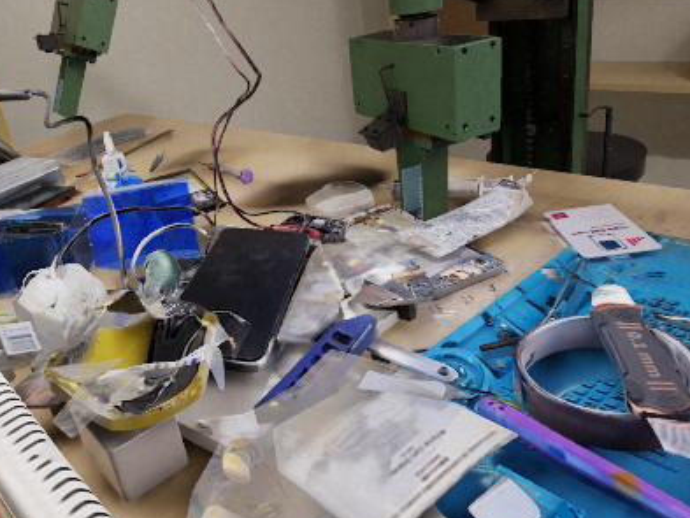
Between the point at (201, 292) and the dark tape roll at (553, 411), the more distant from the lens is the point at (201, 292).
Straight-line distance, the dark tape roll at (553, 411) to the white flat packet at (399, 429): 0.080 m.
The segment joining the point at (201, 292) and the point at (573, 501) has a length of 0.262 m.
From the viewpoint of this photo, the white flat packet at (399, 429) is 0.321 m away.
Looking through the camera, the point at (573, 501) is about 0.307 m away.
